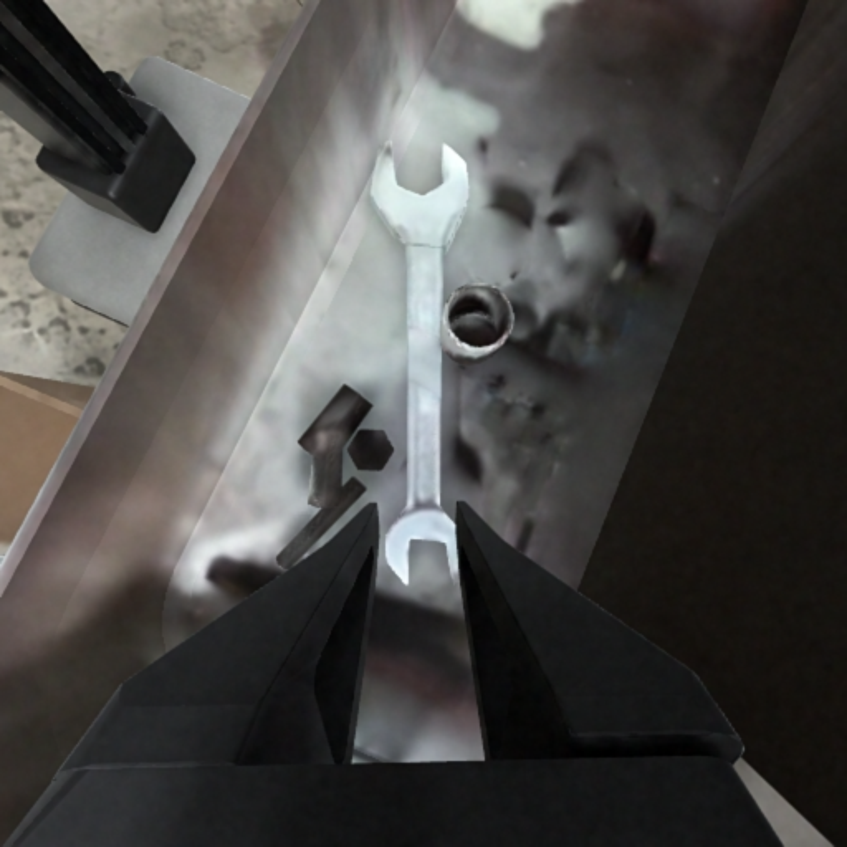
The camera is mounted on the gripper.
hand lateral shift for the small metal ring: 0.02m right
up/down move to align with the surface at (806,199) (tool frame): 0.10m up
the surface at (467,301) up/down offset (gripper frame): 0.07m up
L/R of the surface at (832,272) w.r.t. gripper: right
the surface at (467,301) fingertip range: 0.09m
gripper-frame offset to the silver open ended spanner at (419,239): 0.00m right, 0.09m up, 0.06m forward
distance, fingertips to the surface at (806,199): 0.17m
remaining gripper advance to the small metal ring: 0.05m
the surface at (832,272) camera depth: 0.09m
